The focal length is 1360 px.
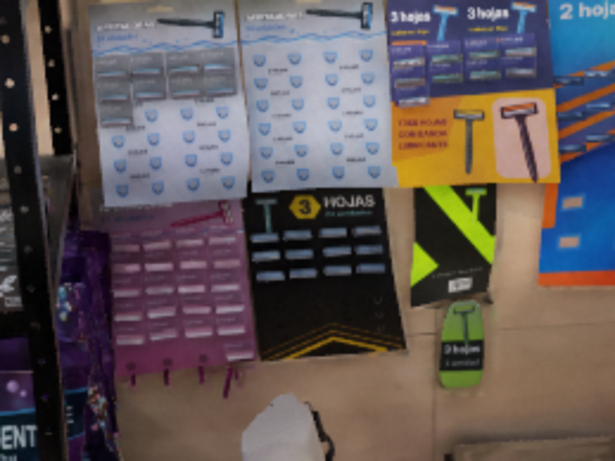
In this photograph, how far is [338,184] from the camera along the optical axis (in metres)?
2.010

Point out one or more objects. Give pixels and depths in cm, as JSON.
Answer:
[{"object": "white razor display card", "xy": [193, 53], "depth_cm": 190.7}]

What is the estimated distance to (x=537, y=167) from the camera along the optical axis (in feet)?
6.631

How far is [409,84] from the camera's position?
1.945 m

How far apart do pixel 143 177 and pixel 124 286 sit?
20.5 centimetres

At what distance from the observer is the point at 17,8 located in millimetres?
1419

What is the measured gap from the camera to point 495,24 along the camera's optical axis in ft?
6.314

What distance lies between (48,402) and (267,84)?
0.560 m

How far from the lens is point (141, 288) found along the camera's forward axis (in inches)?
81.94

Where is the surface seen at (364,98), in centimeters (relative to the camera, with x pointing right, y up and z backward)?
(8.2, 19.2, -196.5)

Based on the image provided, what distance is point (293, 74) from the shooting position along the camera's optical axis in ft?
6.366

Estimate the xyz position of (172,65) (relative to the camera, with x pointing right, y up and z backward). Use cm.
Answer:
(-19.2, 23.4, -191.1)

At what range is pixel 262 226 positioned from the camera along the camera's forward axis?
206.4cm

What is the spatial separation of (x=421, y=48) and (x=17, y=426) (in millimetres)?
759
